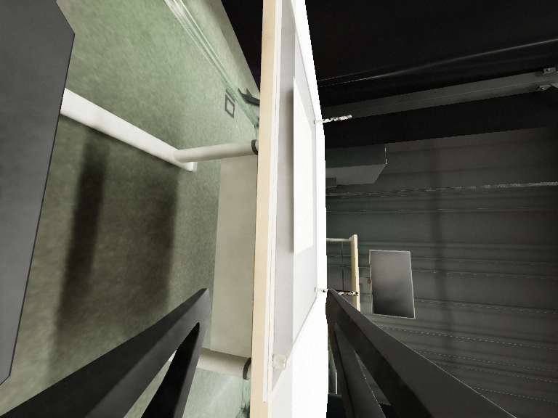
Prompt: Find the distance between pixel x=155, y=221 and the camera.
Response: 72.9 centimetres

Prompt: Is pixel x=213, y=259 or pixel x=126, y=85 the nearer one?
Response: Pixel x=126, y=85

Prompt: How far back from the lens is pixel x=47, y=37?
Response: 28.4 centimetres

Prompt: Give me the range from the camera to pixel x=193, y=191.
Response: 92.7 centimetres

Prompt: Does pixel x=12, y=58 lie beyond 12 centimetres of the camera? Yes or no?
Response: Yes

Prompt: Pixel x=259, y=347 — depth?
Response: 18.4 centimetres

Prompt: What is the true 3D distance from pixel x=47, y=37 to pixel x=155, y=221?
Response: 54.5 centimetres

